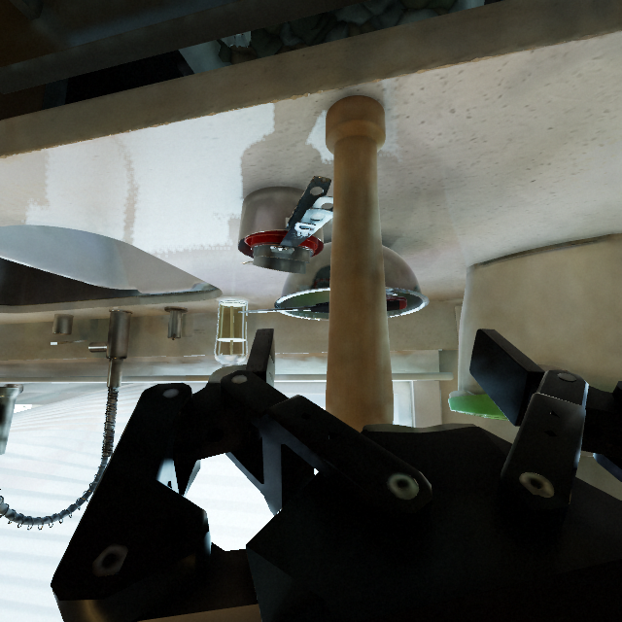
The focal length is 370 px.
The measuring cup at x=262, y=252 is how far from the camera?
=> The measuring cup at x=262, y=252 sits about 34.3 centimeters away.
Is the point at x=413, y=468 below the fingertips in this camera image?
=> Yes.
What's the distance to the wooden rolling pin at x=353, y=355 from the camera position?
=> 19.8 centimeters.
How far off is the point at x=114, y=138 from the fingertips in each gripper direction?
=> 16.5 centimeters to the left, 9.2 centimeters up and 14.9 centimeters forward in the gripper frame.
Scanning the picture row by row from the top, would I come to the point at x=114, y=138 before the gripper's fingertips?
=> Yes.
